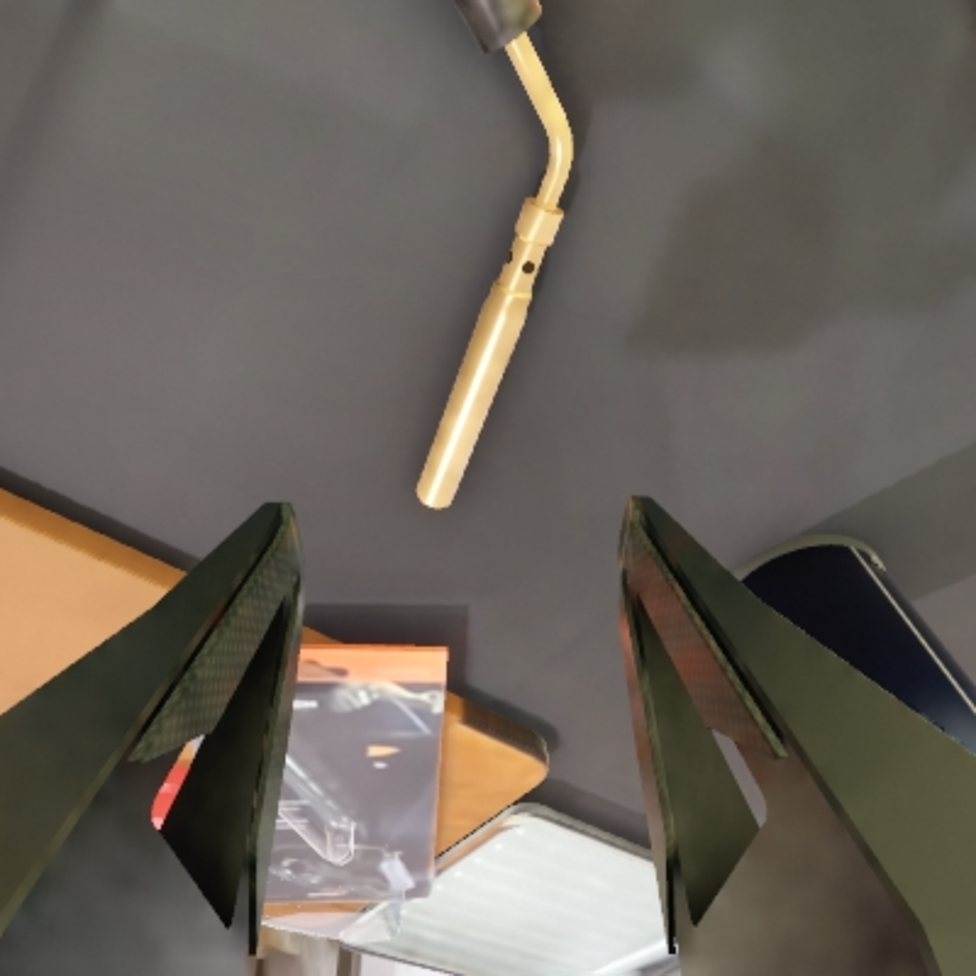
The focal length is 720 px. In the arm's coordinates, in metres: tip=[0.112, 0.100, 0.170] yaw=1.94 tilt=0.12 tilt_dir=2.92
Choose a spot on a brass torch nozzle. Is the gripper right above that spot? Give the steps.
Brass torch nozzle: pixel (445, 464)
Going straight down, the gripper lands at: (441, 301)
Error right in the image ≈ 0.000 m
Error up in the image ≈ -0.047 m
Image right, in the arm's axes = (cos(yaw), sin(yaw)) = (cos(1.94), sin(1.94)) = (-0.361, 0.933)
Image up, in the arm's axes = (-sin(yaw), cos(yaw)) = (-0.933, -0.361)
Move = error right · image right + error up · image up = 0.000 · (-0.361, 0.933) + (-0.047) · (-0.933, -0.361) = (0.044, 0.017) m
Goal = tip + move = (0.112, 0.100) + (0.044, 0.017) = (0.156, 0.117) m
Distance to move = √(0.044² + 0.017²) = 0.047 m
Lined up (within 0.02 m)? 0.047 ≥ 0.02, so no
